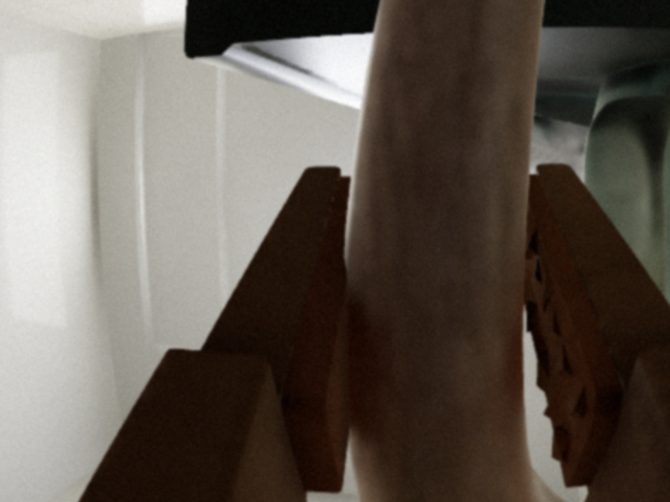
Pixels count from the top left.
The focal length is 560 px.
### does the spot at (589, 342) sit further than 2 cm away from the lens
Yes.

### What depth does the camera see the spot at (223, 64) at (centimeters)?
22.0 cm.

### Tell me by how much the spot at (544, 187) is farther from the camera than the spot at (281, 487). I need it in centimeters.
2.1 cm.

